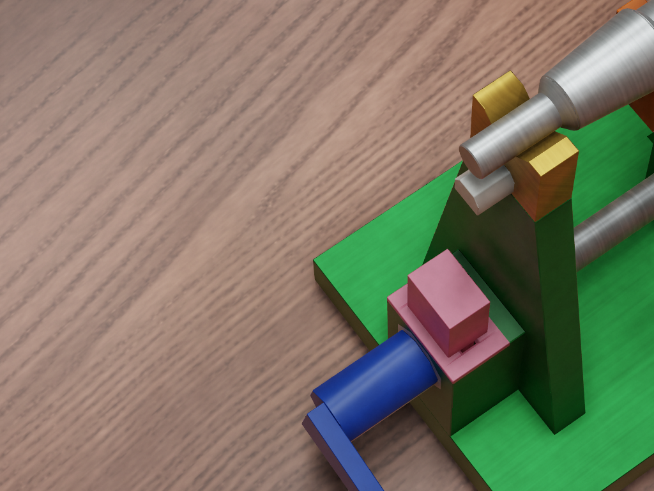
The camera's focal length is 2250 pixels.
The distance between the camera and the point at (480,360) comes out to 634 millimetres.
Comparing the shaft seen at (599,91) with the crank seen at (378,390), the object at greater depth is the crank.
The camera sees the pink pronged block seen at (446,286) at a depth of 619 millimetres.
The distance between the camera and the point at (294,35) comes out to 755 millimetres.
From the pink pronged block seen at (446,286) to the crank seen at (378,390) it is 40 millimetres.
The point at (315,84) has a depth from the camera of 747 millimetres.
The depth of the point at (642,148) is 712 millimetres.
